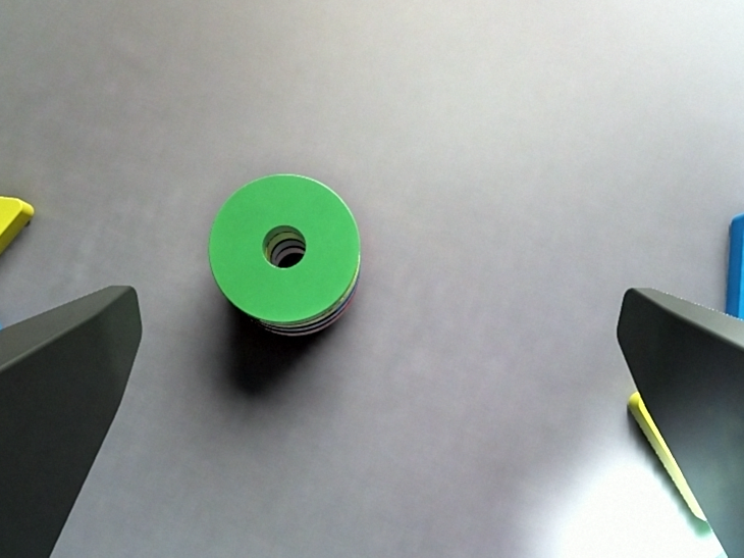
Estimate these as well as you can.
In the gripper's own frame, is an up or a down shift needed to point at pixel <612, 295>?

Down

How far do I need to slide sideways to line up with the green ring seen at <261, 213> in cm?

Left 3 cm

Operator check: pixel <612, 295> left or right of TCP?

Right

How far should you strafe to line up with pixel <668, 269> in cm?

Right 11 cm

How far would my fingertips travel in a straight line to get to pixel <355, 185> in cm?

~11 cm

